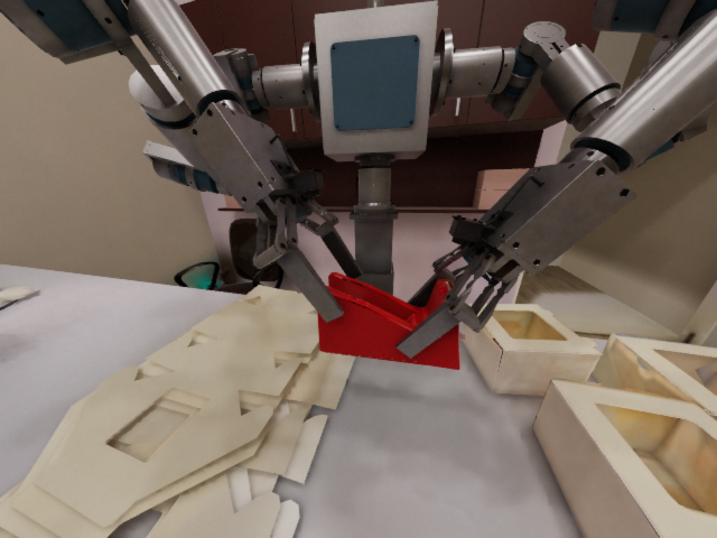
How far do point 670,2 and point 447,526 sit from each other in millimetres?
460

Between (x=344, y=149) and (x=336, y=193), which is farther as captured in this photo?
(x=336, y=193)

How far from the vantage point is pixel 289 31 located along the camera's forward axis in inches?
47.96

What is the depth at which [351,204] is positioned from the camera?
5.816ft

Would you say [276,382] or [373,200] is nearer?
[276,382]

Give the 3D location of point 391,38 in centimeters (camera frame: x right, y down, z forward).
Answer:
(7.3, -51.1, 46.3)

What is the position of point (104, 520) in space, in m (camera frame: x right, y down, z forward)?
(-0.237, 0.235, 0.195)

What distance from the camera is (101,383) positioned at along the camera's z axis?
32.4 centimetres

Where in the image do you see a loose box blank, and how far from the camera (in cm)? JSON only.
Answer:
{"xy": [303, 452], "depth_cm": 25.5}

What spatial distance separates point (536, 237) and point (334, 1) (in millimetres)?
1724

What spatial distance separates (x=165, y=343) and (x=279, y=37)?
1.728 metres

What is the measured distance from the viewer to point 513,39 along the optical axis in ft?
3.295

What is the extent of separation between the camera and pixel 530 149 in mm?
1351

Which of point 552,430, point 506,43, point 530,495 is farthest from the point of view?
point 506,43

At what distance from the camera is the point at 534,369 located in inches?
12.07

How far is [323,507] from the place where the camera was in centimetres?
21.7

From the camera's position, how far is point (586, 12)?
3.020ft

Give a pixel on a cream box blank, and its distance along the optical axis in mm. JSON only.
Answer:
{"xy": [158, 443], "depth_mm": 254}

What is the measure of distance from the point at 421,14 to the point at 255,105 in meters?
0.468
